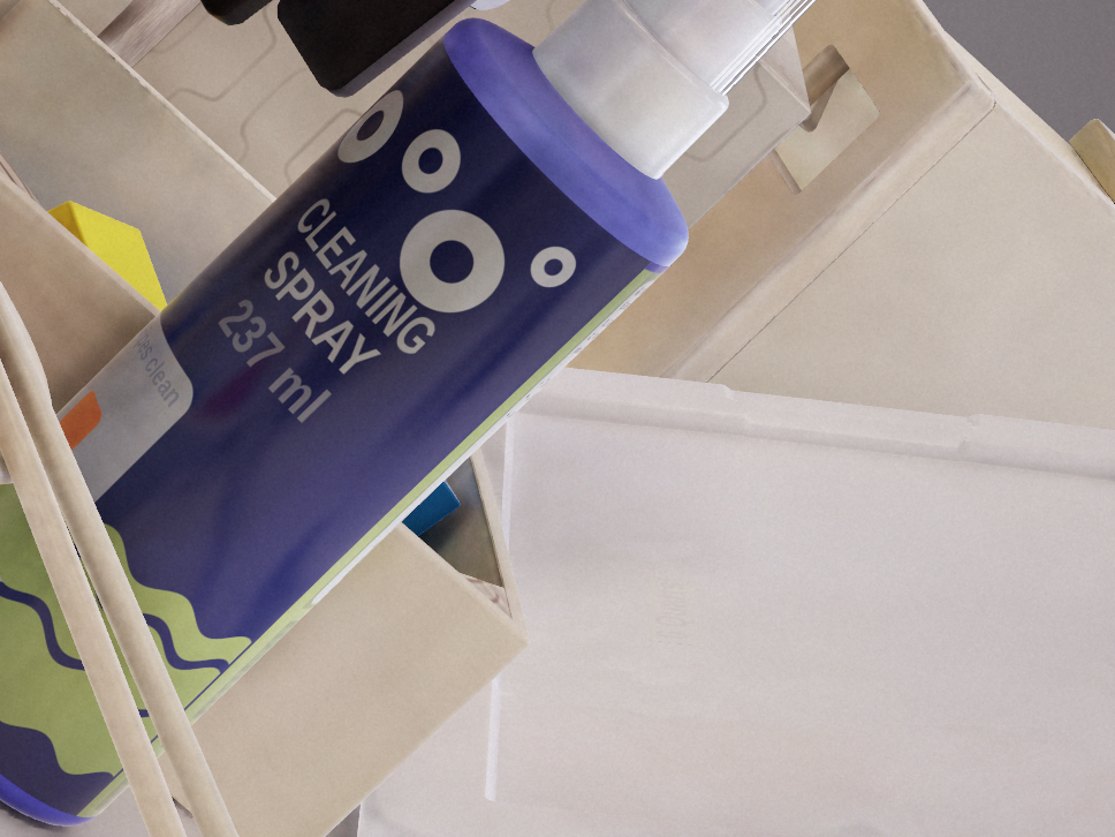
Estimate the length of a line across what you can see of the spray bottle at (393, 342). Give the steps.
Real span ≈ 4.9 cm
Edges: (266, 209), (487, 440)
Apparent span = √((487 − 266)² + (440 − 209)²) = 320 px
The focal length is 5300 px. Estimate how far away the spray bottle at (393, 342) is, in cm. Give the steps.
Distance = focal length × real span ÷ apparent span = 5300 × 4.9 ÷ 320 = 81.2 cm
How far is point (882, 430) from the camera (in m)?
1.228
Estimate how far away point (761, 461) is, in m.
1.207
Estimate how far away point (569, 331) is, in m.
0.813
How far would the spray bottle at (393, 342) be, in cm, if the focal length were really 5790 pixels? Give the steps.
Distance = focal length × real span ÷ apparent span = 5790 × 4.9 ÷ 320 = 88.7 cm
